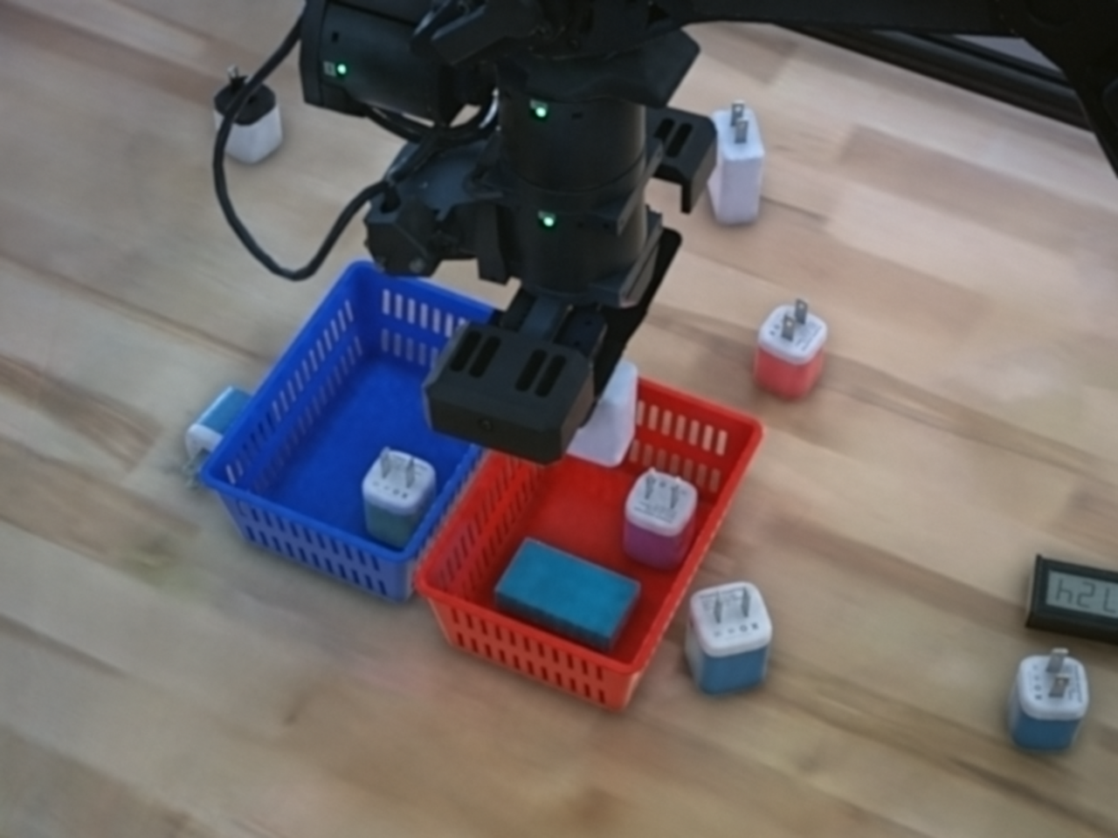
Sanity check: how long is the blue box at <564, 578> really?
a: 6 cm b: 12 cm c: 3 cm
a
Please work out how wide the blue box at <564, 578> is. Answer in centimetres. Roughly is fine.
4 cm.
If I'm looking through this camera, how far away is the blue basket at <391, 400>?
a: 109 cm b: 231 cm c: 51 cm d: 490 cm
a
